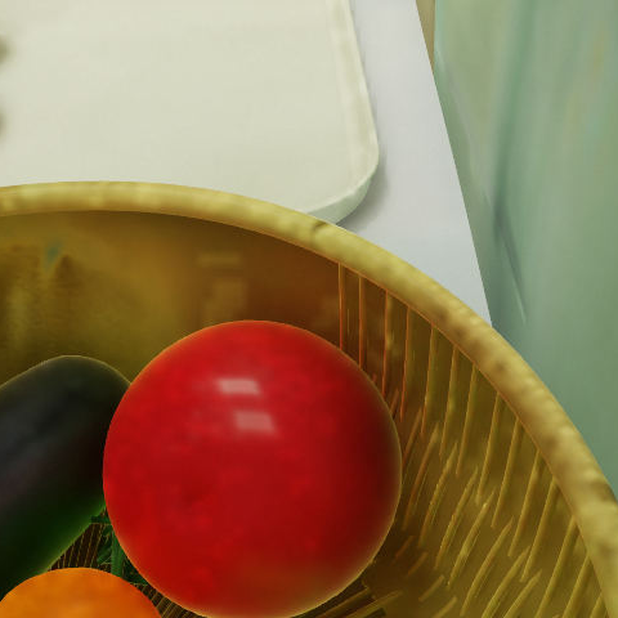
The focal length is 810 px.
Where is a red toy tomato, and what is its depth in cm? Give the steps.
Position in the image: (224, 478)
Endpoints: (103, 469), (401, 469)
Span in the image = 401 − 103 = 298 px
Real span ≈ 6.9 cm
Distance from the camera = focal length × real span / span in the image = 810 × 6.9 / 298 = 18.8 cm
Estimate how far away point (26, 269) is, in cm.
23.2
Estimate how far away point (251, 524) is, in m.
0.170
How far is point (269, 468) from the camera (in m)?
0.169
